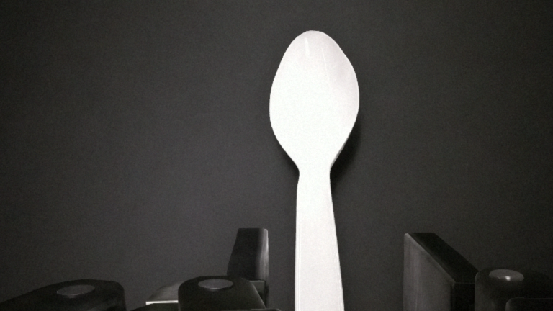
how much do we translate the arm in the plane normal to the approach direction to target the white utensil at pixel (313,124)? Adjust 0.1cm to the left and 3.1cm up.
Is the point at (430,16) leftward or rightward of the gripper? Looks like right.
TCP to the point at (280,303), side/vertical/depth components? 1.3cm to the left, 1.8cm down and 3.2cm forward in the hand's frame.
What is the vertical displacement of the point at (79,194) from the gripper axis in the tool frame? I'd say 0.9cm up.
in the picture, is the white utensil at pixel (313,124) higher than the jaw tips Yes.
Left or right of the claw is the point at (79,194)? Left, that's it.
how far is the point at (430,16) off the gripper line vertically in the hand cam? Move 7.2cm up.
